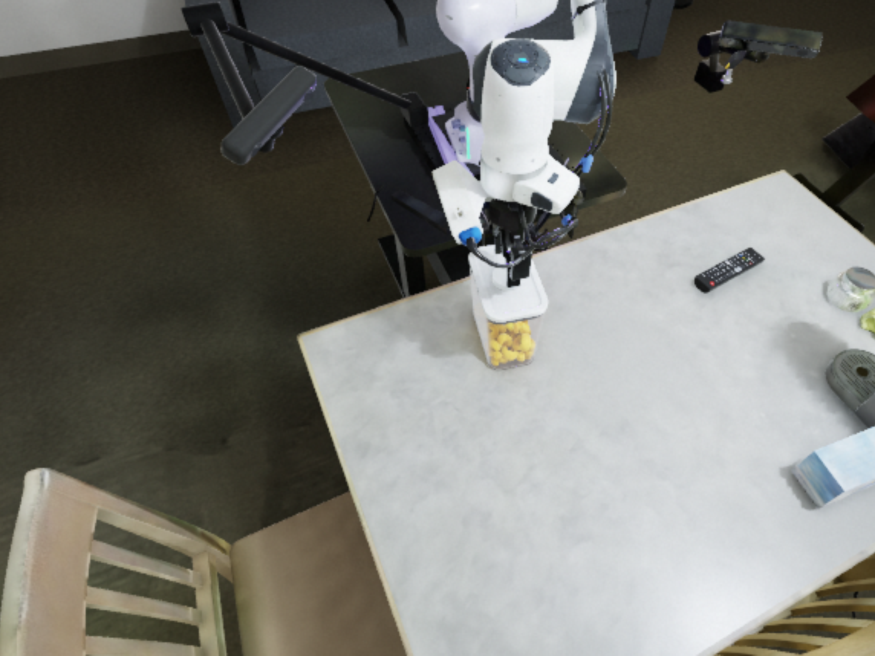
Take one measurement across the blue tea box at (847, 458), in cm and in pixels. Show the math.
Physical size ≈ 8.7 cm
Endpoints: (839, 440), (861, 490)
Size in pixels = √((861 − 839)² + (490 − 440)²) = 55 px
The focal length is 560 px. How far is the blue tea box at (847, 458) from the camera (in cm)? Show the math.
Depth = focal length × physical size / size in pixels = 560 × 8.7 / 55 = 88.6 cm
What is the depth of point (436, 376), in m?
1.000
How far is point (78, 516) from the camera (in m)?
0.766
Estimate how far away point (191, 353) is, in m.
1.896
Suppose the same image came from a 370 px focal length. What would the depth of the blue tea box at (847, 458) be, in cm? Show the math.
Depth = focal length × physical size / size in pixels = 370 × 8.7 / 55 = 58.5 cm
